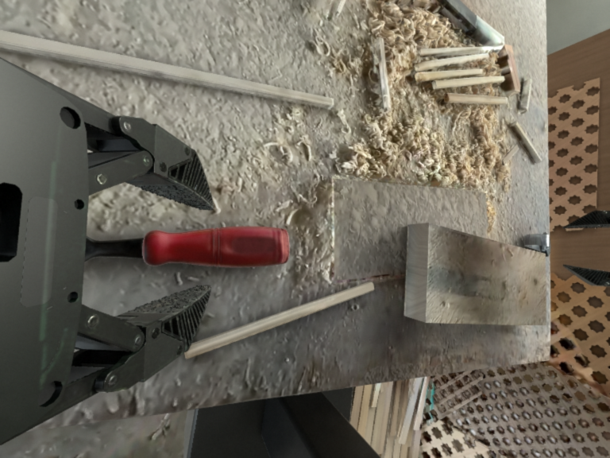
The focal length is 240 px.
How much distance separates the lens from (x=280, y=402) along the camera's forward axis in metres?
0.698

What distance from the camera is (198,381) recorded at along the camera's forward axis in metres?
0.208

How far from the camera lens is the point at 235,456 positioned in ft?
2.459

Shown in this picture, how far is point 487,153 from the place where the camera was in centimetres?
41.1

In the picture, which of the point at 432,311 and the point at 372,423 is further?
the point at 372,423

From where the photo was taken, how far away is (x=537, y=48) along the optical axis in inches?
21.02

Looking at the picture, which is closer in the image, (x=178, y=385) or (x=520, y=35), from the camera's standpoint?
(x=178, y=385)

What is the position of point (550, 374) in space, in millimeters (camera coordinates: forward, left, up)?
(1047, -1062, -626)

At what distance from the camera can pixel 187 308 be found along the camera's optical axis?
142 millimetres

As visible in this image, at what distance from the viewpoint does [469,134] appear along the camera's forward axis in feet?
1.317

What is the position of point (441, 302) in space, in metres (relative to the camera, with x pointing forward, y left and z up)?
(0.297, -0.167, -0.090)

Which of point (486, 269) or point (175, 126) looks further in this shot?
point (486, 269)

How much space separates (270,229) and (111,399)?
0.176 meters

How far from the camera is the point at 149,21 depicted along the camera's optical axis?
0.687 feet

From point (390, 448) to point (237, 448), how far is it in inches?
31.79

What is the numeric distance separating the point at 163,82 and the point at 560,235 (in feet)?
5.321

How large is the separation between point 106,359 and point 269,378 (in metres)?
0.167
